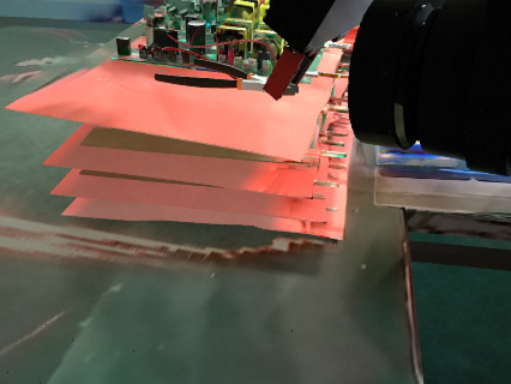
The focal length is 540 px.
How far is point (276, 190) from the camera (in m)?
0.546
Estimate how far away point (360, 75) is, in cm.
20.4
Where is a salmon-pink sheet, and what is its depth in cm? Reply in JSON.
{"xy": [293, 179], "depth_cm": 55.8}
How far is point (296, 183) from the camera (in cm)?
55.4
